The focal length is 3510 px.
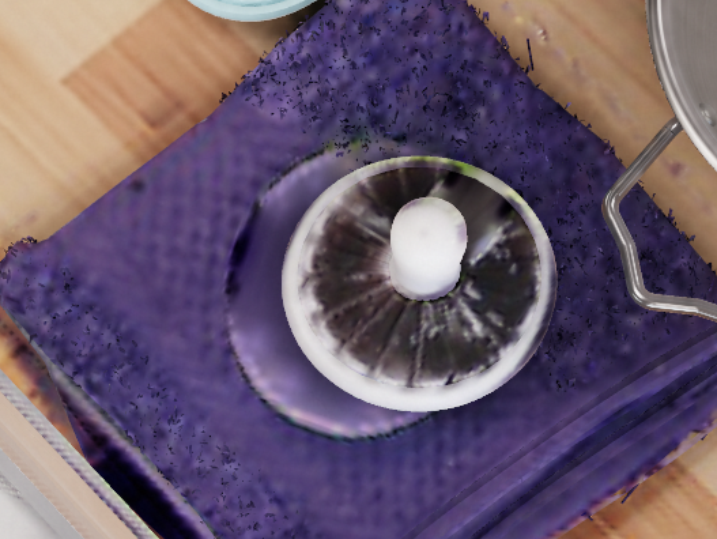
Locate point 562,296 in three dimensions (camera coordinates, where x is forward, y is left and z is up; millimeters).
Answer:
(621, -36, -5)

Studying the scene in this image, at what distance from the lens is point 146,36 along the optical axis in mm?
657

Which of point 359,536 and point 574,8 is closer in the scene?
point 359,536

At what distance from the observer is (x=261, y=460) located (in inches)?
23.98

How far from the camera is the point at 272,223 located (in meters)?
0.628

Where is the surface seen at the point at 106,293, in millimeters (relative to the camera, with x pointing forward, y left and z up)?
(623, 45, -4)

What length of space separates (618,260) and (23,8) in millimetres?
124

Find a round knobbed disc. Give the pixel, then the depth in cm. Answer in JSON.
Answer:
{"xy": [384, 296], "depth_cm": 60.5}

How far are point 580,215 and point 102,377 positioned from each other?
90 mm

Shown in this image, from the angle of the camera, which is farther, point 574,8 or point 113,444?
point 574,8

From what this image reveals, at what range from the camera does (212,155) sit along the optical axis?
635 millimetres

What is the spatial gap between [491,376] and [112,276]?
0.241 ft

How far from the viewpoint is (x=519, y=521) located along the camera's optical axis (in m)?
0.606

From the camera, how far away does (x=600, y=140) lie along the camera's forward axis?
0.635m

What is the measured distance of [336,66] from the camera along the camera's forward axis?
64.2 cm

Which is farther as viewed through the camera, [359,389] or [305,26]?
[305,26]

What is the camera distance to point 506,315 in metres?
0.604
